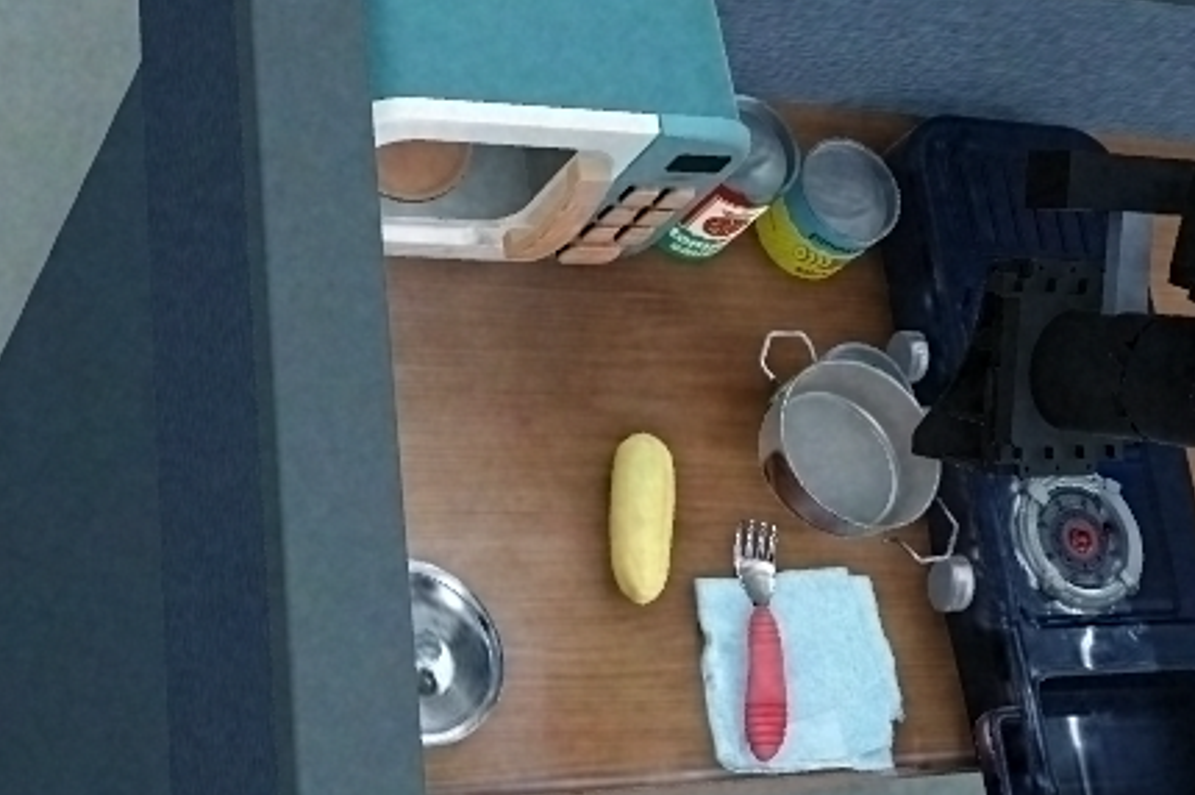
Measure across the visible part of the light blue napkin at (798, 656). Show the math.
True size ≈ 10.8 cm
Edges: (792, 569), (808, 769)
Size in pixels = √((808 - 792)² + (769 - 569)²) = 201 px
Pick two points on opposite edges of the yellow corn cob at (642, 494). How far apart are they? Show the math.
True size ≈ 9.0 cm
Edges: (636, 602), (646, 434)
Size in pixels = √((646 - 636)² + (602 - 434)²) = 168 px
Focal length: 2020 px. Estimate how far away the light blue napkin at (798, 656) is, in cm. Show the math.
Distance from the camera = focal length × true size / size in pixels = 2020 × 10.8 / 201 = 108.5 cm
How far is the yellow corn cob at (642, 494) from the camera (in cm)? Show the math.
Distance from the camera = focal length × true size / size in pixels = 2020 × 9.0 / 168 = 108.2 cm
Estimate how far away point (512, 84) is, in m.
0.941
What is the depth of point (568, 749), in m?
1.015
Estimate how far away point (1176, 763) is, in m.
1.136
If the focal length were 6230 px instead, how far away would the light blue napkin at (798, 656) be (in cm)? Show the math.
Distance from the camera = focal length × true size / size in pixels = 6230 × 10.8 / 201 = 334.7 cm
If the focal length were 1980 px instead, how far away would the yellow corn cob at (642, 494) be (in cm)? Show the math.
Distance from the camera = focal length × true size / size in pixels = 1980 × 9.0 / 168 = 106.1 cm
